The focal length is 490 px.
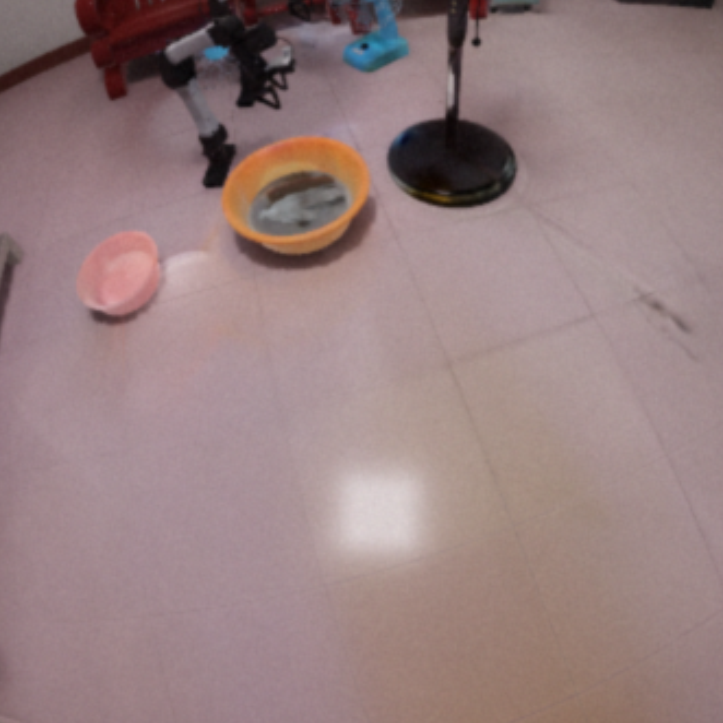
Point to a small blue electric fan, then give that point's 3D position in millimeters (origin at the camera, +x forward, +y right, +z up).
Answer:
(381, 42), at (1704, 69, 1313)

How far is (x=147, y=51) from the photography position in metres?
1.69

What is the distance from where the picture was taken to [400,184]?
1.36 metres

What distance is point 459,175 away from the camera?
1.31m

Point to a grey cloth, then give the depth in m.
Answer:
(302, 206), 1.308 m

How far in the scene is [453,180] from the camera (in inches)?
51.50

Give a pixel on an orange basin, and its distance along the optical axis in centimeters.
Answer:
(271, 167), 136.5 centimeters

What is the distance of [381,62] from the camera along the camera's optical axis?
1690mm

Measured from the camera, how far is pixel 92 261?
4.201 feet

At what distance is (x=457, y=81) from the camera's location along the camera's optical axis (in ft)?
3.72

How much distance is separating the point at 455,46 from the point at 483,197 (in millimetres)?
442

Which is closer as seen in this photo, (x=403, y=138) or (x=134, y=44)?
(x=403, y=138)

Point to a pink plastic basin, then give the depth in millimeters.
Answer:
(134, 276), 1319 millimeters

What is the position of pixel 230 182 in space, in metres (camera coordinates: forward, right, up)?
(1.273, -0.377, 0.497)

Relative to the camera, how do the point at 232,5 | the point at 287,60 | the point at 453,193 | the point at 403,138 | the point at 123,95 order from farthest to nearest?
the point at 123,95
the point at 232,5
the point at 403,138
the point at 453,193
the point at 287,60

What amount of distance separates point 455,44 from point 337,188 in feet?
1.76

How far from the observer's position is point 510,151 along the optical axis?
4.480ft

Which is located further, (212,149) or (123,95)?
(123,95)

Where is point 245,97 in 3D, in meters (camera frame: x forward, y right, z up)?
(1.645, -0.464, 1.006)

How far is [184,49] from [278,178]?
492 mm

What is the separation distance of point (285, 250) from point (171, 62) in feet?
2.08

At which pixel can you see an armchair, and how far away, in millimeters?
[138,27], 1594 millimeters
